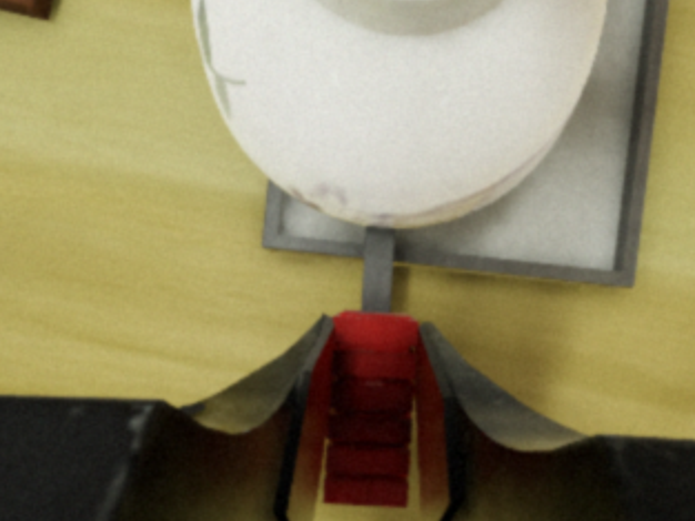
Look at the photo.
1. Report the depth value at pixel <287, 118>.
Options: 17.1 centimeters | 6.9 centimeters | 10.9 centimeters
10.9 centimeters
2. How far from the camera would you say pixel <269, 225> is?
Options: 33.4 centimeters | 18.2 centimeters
18.2 centimeters
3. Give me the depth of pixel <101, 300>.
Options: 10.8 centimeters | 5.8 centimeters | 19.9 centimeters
19.9 centimeters
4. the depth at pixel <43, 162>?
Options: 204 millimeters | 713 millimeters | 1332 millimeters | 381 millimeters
204 millimeters
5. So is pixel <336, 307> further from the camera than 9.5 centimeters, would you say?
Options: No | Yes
Yes
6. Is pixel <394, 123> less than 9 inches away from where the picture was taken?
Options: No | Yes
Yes
